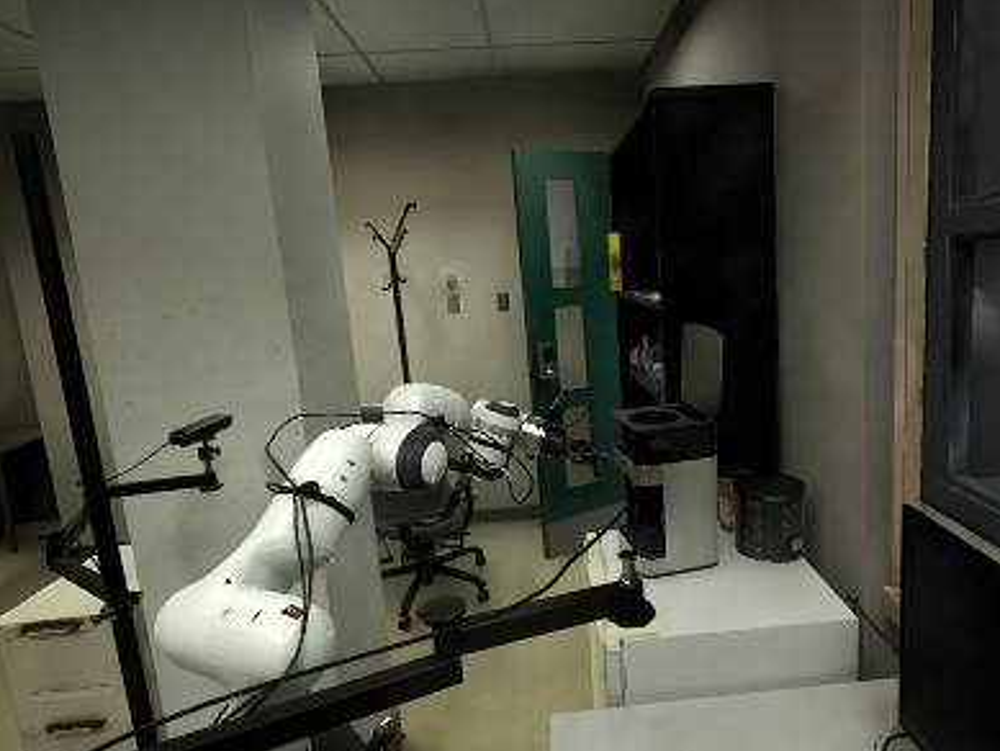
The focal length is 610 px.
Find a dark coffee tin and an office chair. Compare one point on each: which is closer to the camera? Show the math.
Dark coffee tin: at (754, 538), depth ≈ 145.0 cm
Office chair: at (430, 520), depth ≈ 267.6 cm
Comparison: 145.0 < 267.6
Closer: dark coffee tin
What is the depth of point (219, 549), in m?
1.50
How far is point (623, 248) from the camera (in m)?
2.30
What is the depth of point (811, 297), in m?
1.44
